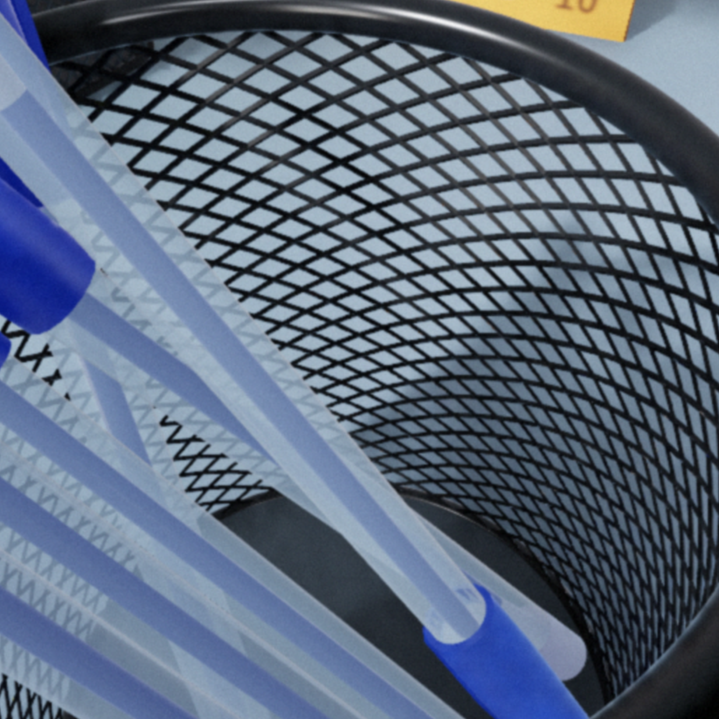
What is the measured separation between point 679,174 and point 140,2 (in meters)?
0.057

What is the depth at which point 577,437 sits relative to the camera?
13.4cm

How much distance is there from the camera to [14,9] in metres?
0.097

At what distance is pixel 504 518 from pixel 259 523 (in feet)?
0.135

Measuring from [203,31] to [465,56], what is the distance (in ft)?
0.091

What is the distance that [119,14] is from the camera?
10.4 centimetres

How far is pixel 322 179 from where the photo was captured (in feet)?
0.410

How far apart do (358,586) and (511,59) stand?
0.307 feet

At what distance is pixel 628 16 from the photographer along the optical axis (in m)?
0.272

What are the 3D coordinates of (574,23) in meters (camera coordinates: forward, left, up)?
(0.278, -0.059, 0.093)

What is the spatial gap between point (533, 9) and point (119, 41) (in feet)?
0.654

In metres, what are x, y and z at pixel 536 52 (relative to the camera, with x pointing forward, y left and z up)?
(0.099, -0.017, 0.030)

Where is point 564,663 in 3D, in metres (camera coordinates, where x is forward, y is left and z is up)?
(0.148, -0.030, -0.044)

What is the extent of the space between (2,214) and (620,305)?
6.5 cm

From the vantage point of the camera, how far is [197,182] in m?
0.123

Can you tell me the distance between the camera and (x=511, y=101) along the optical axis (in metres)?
0.107

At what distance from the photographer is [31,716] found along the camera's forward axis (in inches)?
5.32

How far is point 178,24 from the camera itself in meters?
0.106
